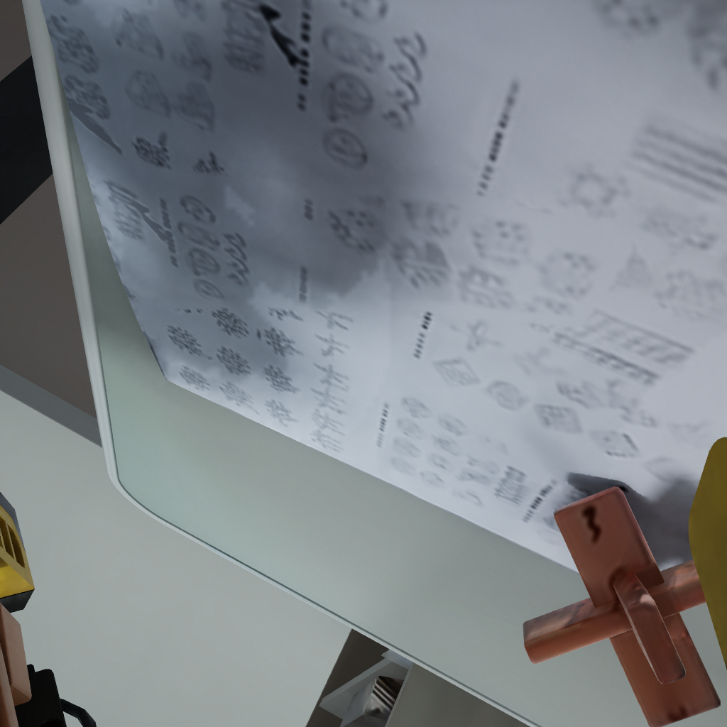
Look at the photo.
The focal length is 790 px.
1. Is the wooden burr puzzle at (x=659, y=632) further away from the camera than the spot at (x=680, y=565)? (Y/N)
N.
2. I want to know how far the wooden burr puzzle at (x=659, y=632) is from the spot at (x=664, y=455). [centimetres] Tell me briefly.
It's about 6.0 centimeters.
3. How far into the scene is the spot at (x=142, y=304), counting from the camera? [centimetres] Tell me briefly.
Maybe 36.6 centimeters.
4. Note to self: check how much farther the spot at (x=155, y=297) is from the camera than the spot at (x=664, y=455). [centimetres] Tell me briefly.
Around 7.5 centimeters deeper.
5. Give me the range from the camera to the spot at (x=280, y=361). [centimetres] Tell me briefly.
It's roughly 35.0 centimeters from the lens.
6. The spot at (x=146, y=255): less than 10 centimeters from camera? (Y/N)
N.
